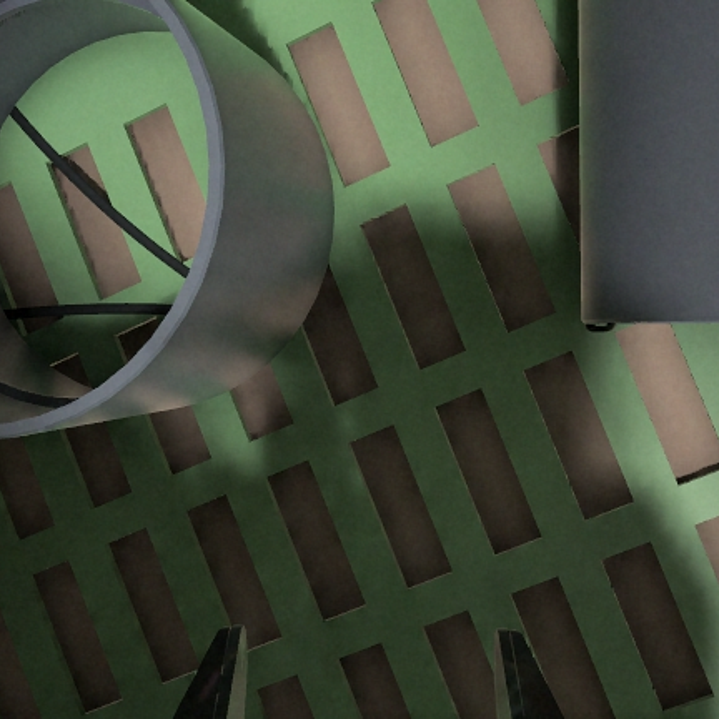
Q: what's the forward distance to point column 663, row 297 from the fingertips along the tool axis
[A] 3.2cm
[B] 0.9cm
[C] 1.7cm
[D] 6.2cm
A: A
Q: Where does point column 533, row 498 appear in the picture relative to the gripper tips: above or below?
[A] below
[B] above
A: B
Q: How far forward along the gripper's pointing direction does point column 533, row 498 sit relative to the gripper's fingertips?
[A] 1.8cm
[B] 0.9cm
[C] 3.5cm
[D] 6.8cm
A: D
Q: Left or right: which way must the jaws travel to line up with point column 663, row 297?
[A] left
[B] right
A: B
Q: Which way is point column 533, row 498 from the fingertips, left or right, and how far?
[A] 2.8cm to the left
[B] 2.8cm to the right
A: B
